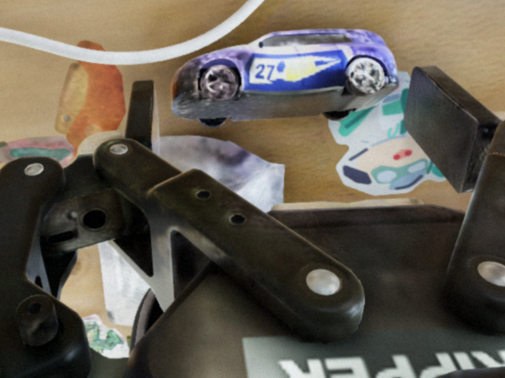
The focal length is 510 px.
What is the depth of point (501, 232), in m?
0.08
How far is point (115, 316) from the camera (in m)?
0.25
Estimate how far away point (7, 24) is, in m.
0.17
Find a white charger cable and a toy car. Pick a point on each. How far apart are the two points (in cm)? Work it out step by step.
White charger cable: pixel (165, 53), depth ≈ 14.5 cm
Toy car: pixel (333, 69), depth ≈ 14.8 cm
Difference in the image plane ≈ 4.9 cm
Depth difference = 14.8 − 14.5 = 0.3 cm
Total distance = √(difference in the image plane² + depth difference²) = √(4.9² + 0.3²) = 4.9 cm
